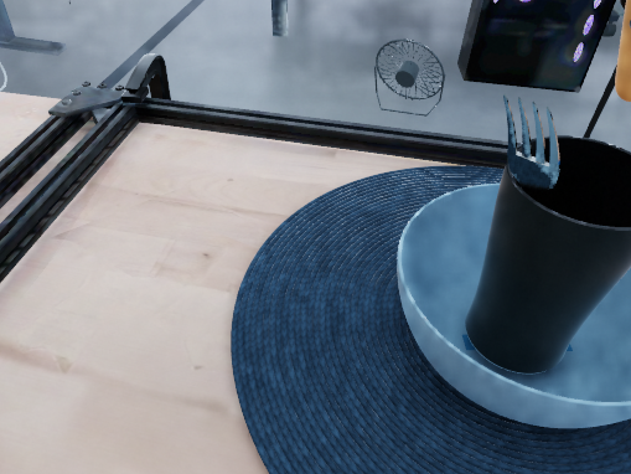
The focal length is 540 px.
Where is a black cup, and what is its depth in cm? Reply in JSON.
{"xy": [622, 211], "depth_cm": 29.2}
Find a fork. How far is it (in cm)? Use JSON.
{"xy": [542, 173], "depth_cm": 24.7}
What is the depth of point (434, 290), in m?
0.38
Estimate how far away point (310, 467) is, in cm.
29.9
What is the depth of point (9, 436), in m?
0.32
